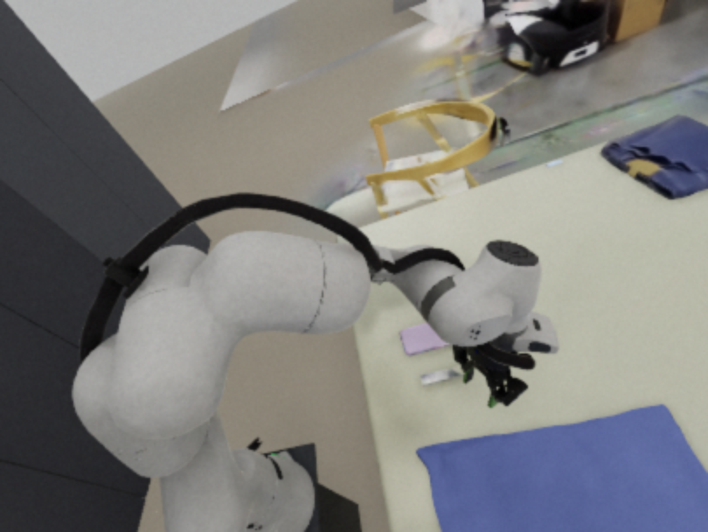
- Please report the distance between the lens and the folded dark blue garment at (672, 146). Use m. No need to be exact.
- 1.07 m
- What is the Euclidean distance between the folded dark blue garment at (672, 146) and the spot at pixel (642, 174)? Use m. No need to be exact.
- 0.13 m
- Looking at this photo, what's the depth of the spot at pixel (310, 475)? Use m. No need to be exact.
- 0.82 m
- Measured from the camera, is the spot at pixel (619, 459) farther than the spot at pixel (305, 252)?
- Yes
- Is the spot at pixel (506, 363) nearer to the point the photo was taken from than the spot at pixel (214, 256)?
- No
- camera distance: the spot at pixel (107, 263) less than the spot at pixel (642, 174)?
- Yes
